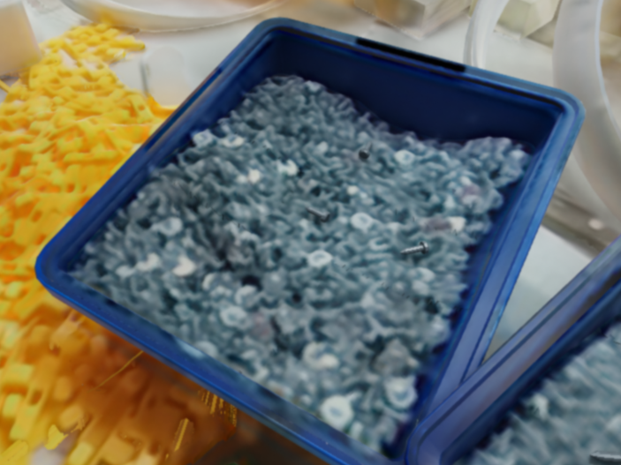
- Estimate how far from the lens point (482,209) is. (in m)
- Around 0.18 meters
- Estimate how far from the lens point (476,348) is. (in m)
- Around 0.13 meters
- Estimate how far from the lens point (199,369) is. (in m)
- Around 0.13 meters
- Estimate how far from the lens point (245,70) is. (in m)
- Around 0.20 meters
